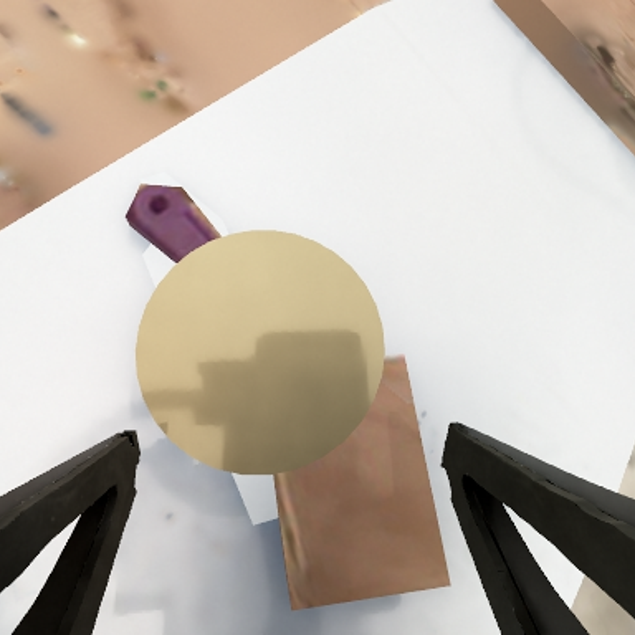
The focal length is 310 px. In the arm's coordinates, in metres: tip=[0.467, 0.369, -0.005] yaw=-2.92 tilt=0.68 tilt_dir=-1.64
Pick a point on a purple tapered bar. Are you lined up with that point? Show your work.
Purple tapered bar: at (187, 229)
Spot straight below the gripper: (273, 435)
Error right in the image ≈ -0.038 m
Error up in the image ≈ 0.099 m
Image right, in the arm's axes = (cos(yaw), sin(yaw)) = (cos(-2.92), sin(-2.92)) = (-0.976, -0.220)
Image up, in the arm's axes = (-sin(yaw), cos(yaw)) = (0.220, -0.976)
Move = error right * image right + error up * image up = -0.038 * (-0.976, -0.220) + 0.099 * (0.220, -0.976) = (0.059, -0.088) m
Target = tip + move = (0.467, 0.369) + (0.059, -0.088) = (0.526, 0.281) m
Length of the move = sqrt(0.059^2 + (-0.088)^2) = 0.106 m
Lined up (within 0.02 m)? 0.106 >= 0.02, so no
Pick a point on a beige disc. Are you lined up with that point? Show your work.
Beige disc: at (272, 303)
Spot straight below the gripper: (273, 435)
Error right in the image ≈ 0.000 m
Error up in the image ≈ 0.051 m
Image right, in the arm's axes = (cos(yaw), sin(yaw)) = (cos(-2.92), sin(-2.92)) = (-0.976, -0.220)
Image up, in the arm's axes = (-sin(yaw), cos(yaw)) = (0.220, -0.976)
Move = error right * image right + error up * image up = 0.000 * (-0.976, -0.220) + 0.051 * (0.220, -0.976) = (0.011, -0.050) m
Target = tip + move = (0.467, 0.369) + (0.011, -0.050) = (0.478, 0.319) m
Length of the move = sqrt(0.011^2 + (-0.050)^2) = 0.051 m
Lined up (within 0.02 m)? 0.051 >= 0.02, so no
